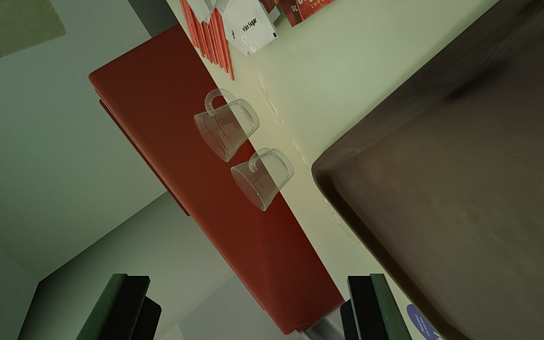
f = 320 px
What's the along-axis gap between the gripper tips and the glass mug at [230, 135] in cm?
The approach-axis offset between the TCP and the glass mug at [230, 135] is 32.1 centimetres.
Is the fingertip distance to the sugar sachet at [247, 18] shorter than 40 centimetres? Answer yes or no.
yes
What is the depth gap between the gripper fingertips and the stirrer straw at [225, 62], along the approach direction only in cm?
Depth-wise, along the approach, the stirrer straw at [225, 62] lies in front of the fingers by 37.3 centimetres.
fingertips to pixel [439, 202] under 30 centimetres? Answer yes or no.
yes
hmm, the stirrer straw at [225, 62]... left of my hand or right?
Measured against the claw, the stirrer straw at [225, 62] lies left.
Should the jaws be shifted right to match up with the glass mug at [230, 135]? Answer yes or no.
no
